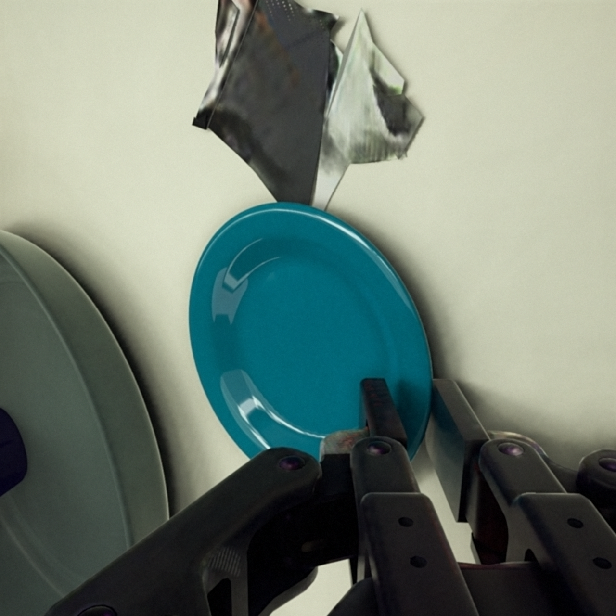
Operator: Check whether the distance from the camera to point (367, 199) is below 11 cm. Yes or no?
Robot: no
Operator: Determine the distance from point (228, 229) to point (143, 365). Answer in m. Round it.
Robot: Just about 0.10 m.
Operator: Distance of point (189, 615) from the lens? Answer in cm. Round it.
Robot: Estimated at 8 cm.
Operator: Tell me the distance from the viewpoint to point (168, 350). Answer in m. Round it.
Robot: Close to 0.25 m.
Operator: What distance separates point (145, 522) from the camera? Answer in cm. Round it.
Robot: 24 cm.
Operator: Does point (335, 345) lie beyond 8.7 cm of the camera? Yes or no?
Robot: yes
